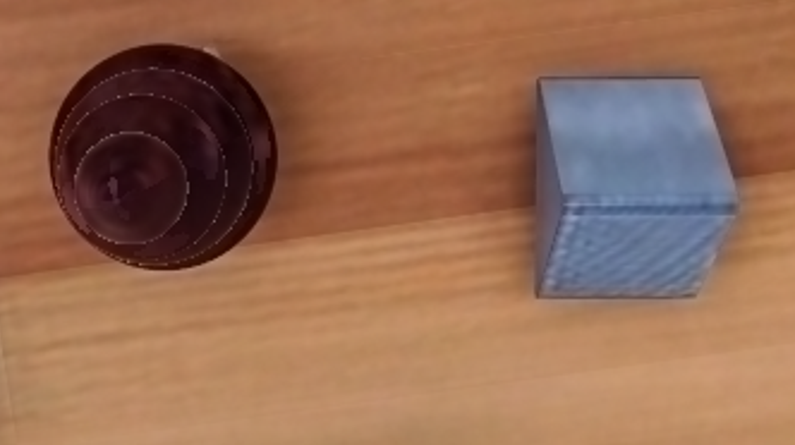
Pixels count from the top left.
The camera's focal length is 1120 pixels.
Prompt: gripper aperture needed for the blue block at (664, 226)? Reply in plain English.
Response: The true width of the blue block at (664, 226) is 3.3 cm.

Prompt: With the gripper opened to 8 cm, will the dark red tiered cone fit between the fingers?
Response: yes

Prompt: Which one is closer to the lens, the blue block at (664, 226) or the dark red tiered cone, in this image? Reply in plain English.
Response: Between the blue block at (664, 226) and the dark red tiered cone, the one that comes first in depth is the dark red tiered cone.

